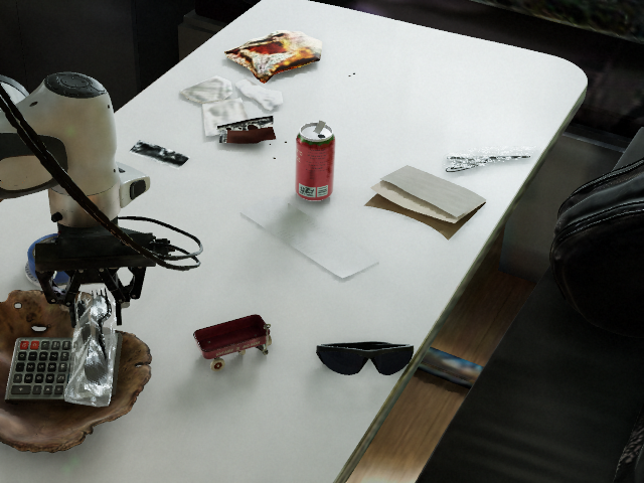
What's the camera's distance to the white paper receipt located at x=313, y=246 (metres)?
approximately 1.83 metres
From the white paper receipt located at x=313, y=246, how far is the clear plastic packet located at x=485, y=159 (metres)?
approximately 0.40 metres
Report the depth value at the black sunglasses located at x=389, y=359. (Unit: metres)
approximately 1.58 metres
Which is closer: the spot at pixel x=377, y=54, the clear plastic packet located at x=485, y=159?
the clear plastic packet located at x=485, y=159
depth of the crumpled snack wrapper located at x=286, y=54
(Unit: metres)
approximately 2.32 metres
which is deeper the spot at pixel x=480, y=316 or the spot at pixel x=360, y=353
the spot at pixel x=480, y=316
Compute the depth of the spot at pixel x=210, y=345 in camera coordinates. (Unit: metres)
approximately 1.59 metres
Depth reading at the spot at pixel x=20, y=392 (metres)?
approximately 1.49 metres
